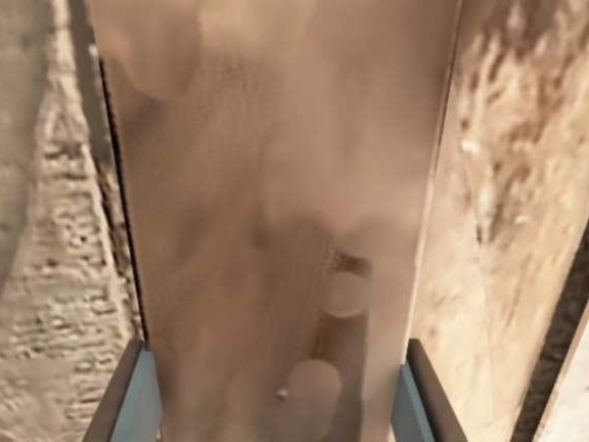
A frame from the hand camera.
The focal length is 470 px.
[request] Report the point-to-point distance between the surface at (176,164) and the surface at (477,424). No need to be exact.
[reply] Approx. 6 in
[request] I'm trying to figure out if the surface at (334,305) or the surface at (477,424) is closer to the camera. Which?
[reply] The surface at (334,305)
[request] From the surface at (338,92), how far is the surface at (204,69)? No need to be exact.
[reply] Approx. 1 in
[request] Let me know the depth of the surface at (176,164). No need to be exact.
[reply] Approx. 4 in
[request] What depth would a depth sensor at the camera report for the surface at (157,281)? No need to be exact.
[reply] Approx. 4 in
